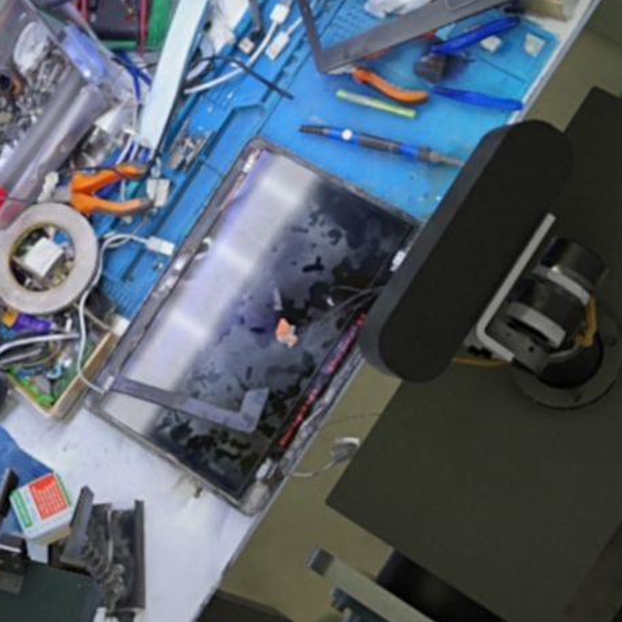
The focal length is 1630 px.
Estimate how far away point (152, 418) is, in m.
1.697
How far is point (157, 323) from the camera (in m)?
1.715
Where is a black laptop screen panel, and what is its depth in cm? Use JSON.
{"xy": [222, 319], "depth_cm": 169.1}
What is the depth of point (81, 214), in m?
1.769
